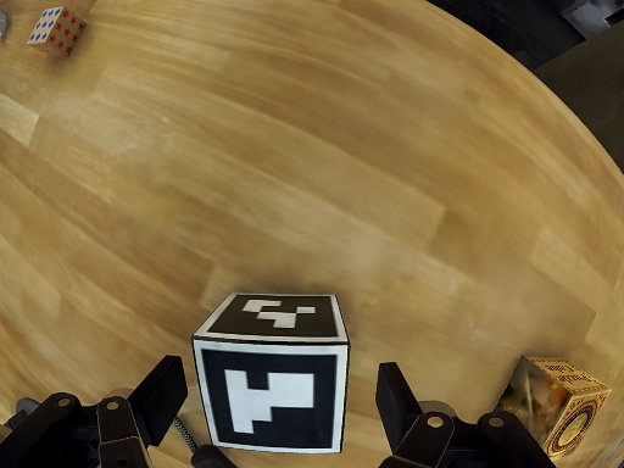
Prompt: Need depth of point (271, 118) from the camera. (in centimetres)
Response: 14.0 centimetres.

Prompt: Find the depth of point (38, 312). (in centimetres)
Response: 15.0 centimetres.

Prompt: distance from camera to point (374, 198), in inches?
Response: 5.7 inches.

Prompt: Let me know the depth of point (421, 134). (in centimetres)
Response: 14.1 centimetres.

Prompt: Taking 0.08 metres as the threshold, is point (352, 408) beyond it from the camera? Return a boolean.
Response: True

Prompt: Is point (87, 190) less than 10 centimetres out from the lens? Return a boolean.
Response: False

